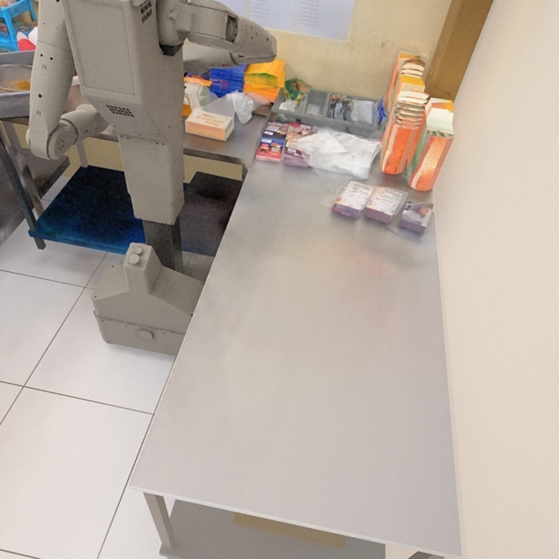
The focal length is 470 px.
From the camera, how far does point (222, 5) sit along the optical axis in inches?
53.42

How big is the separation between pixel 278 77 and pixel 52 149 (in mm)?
1137

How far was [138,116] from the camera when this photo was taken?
1.430 meters

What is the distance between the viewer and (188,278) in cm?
205.9

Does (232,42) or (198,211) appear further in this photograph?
(198,211)

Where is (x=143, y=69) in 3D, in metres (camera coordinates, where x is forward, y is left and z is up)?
(1.301, 0.378, 0.582)

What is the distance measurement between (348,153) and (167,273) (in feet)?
3.101

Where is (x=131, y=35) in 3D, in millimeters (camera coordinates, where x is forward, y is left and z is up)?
(1203, 379, 627)

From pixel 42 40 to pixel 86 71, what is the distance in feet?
0.747

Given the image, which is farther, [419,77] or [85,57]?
[419,77]

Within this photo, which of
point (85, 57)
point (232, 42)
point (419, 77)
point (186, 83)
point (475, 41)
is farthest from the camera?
point (186, 83)

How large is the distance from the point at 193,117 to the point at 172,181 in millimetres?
437

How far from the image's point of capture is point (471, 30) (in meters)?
1.751

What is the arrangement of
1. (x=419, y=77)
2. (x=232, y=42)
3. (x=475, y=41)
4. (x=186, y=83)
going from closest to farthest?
(x=232, y=42) < (x=475, y=41) < (x=419, y=77) < (x=186, y=83)

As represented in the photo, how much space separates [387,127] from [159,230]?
3.591 ft

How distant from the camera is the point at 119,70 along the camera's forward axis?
4.204 feet

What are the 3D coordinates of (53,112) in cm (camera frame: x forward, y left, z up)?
(146.1, 70.3, 52.1)

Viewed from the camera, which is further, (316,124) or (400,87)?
(316,124)

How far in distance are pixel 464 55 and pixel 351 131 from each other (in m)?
0.578

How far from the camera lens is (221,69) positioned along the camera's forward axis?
2.209 meters

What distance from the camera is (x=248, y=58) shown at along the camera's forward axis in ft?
5.773

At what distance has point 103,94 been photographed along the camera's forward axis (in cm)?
133.8

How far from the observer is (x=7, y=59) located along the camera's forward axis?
213.6 centimetres
